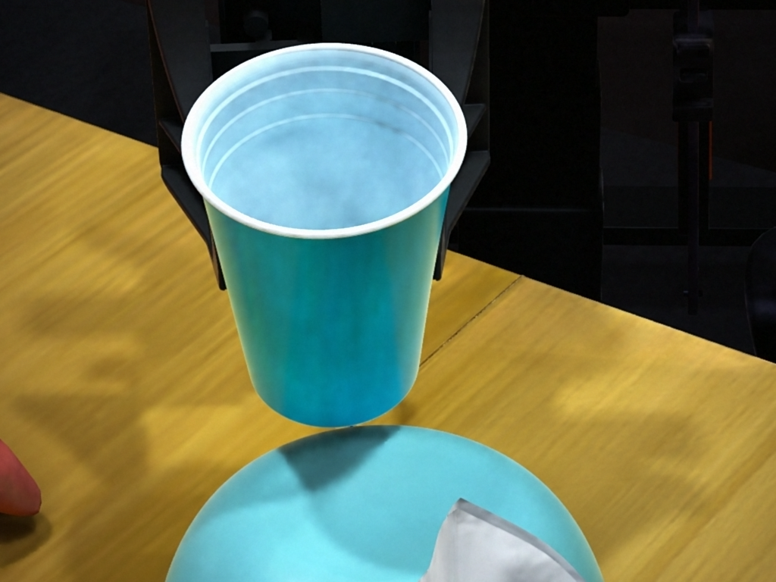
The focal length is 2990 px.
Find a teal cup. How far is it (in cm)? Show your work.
Location: (314, 286)
Endpoints: (294, 46), (403, 398)
Apparent size = √((403 - 294)² + (398 - 46)²) = 368 px
True size ≈ 13.3 cm
Depth = focal length · true size / apparent size = 2990 · 13.3 / 368 = 108.1 cm
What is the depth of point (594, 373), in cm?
124.7
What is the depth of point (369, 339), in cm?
103.7
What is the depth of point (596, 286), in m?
1.659
